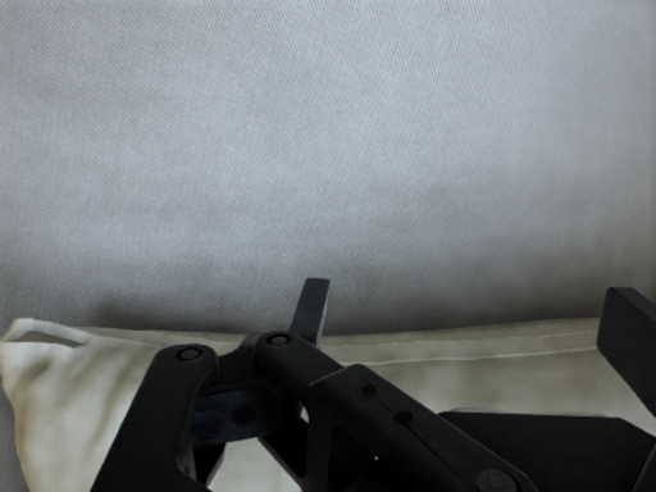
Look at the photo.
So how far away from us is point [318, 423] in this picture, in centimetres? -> 9.5 centimetres.
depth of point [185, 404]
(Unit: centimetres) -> 9.4 centimetres.
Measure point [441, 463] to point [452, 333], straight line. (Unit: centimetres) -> 19.1 centimetres.
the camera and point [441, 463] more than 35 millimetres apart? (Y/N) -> Y.
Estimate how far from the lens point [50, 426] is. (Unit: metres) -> 0.207 metres.
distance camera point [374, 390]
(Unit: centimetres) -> 9.0 centimetres.
